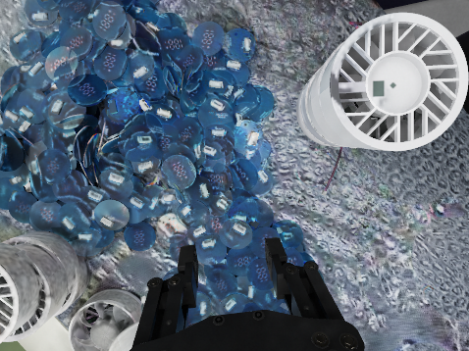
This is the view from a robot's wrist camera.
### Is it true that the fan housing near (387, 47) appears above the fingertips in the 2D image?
yes

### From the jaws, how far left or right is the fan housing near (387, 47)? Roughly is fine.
right by 0.10 meters

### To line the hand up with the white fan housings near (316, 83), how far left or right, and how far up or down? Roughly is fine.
right by 0.06 meters, up by 0.08 meters

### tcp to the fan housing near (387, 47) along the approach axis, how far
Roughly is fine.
0.05 meters

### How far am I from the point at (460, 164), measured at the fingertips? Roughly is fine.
0.26 meters

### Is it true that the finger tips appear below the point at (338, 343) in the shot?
no

